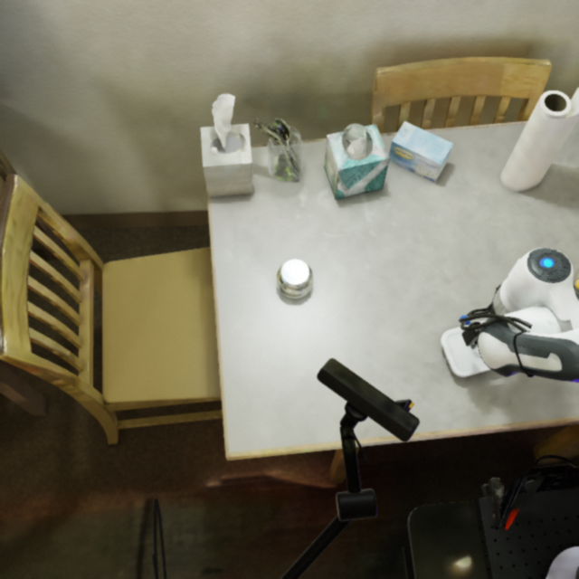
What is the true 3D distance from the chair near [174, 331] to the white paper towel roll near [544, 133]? 3.4 feet.
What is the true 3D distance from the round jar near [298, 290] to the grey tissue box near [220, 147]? 1.2 feet.
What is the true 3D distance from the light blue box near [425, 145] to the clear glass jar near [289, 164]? 1.1 feet.
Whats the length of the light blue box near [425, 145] 0.5 feet.
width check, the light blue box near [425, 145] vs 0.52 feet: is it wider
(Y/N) N.
